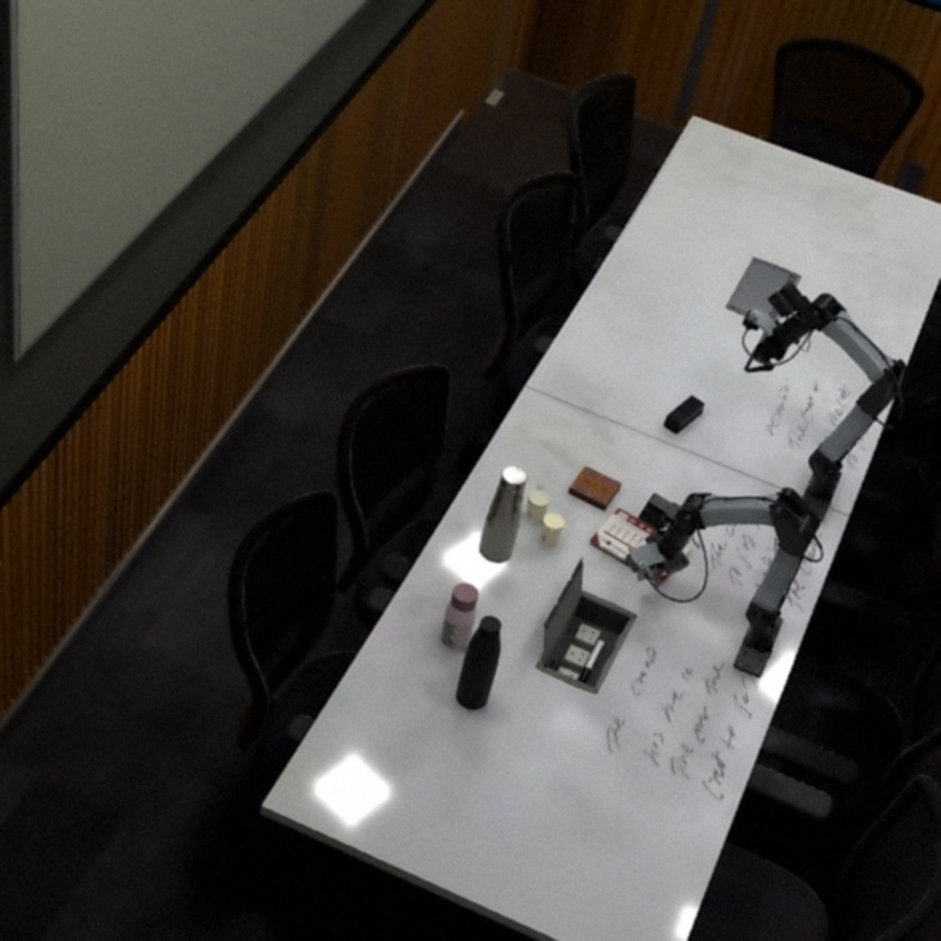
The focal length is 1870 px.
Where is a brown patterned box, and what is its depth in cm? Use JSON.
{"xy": [587, 491], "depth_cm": 464.1}
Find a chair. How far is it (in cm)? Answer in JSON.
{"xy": [297, 540], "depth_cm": 425.0}
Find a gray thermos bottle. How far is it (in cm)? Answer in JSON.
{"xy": [503, 503], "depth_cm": 432.1}
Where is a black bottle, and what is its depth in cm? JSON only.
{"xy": [480, 685], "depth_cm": 406.0}
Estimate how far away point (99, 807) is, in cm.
466.1
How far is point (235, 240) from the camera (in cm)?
501.6
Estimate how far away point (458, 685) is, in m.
4.115
